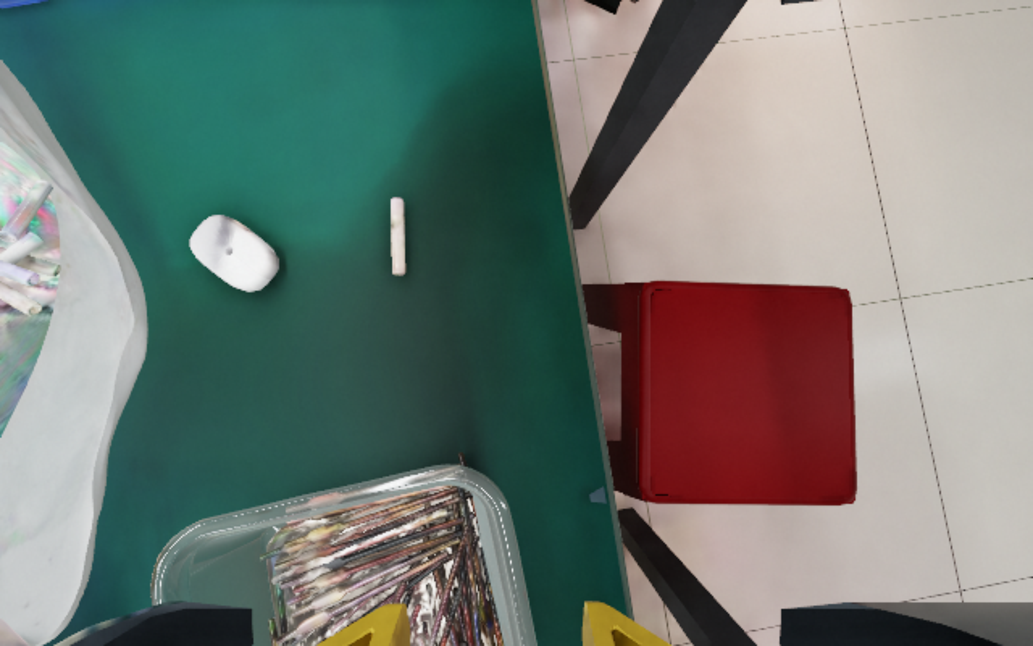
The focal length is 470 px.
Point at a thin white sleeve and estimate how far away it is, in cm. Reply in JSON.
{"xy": [399, 244], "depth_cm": 19.9}
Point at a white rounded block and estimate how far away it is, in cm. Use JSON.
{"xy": [217, 241], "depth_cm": 18.9}
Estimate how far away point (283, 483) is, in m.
0.20
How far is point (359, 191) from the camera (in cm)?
20.5
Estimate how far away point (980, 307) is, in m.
1.01
